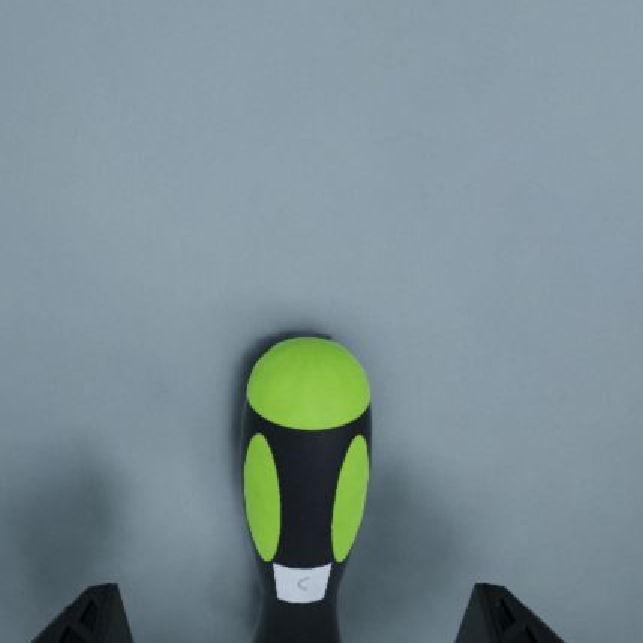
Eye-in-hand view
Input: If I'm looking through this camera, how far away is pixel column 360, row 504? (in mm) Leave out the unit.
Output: 137
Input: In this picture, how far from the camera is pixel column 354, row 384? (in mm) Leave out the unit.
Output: 126
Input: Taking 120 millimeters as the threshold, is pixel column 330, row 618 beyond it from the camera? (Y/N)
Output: Y
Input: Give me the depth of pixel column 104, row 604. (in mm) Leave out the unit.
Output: 99
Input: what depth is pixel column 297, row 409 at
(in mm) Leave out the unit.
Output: 121
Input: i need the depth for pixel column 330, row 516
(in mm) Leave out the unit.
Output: 132
